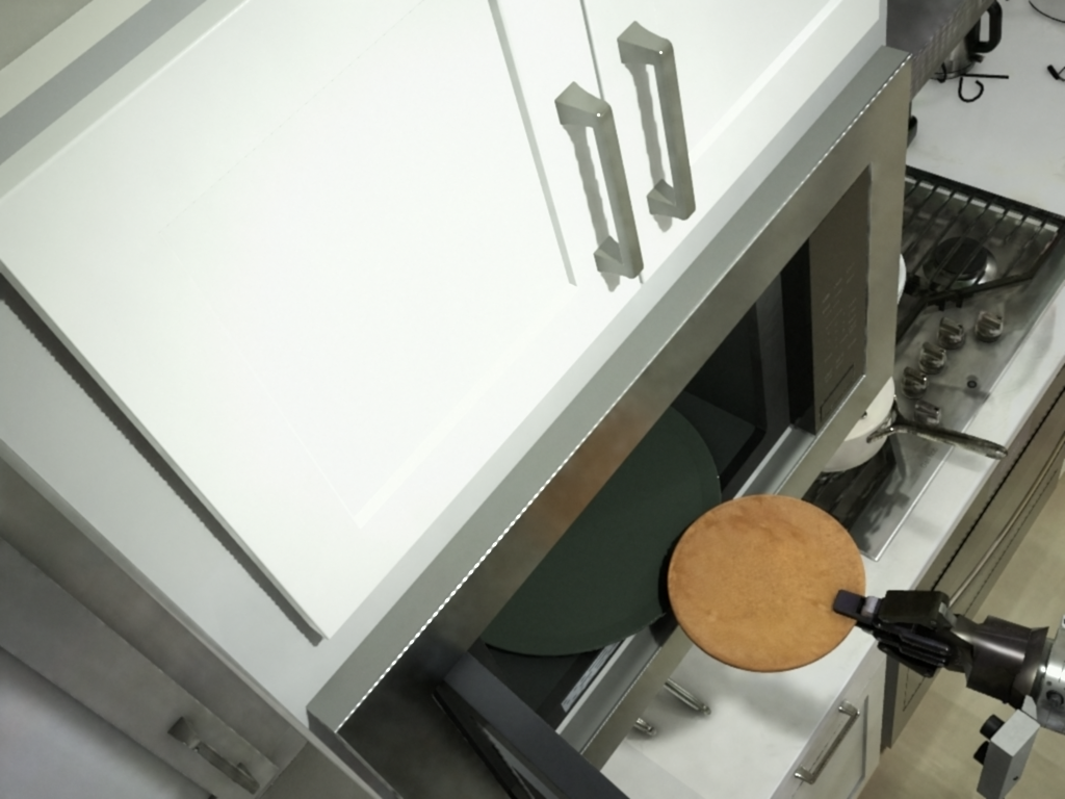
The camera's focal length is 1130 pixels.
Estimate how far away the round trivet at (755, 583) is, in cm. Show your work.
Physical size ≈ 18.4 cm
Edge pixels: (667, 583), (865, 583)
Size in the image = 865 − 667 = 198 px
Distance = focal length × physical size / size in the image = 1130 × 18.4 / 198 = 105.0 cm
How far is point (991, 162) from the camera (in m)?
2.228
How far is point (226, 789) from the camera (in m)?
1.171
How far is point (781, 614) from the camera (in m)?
1.048
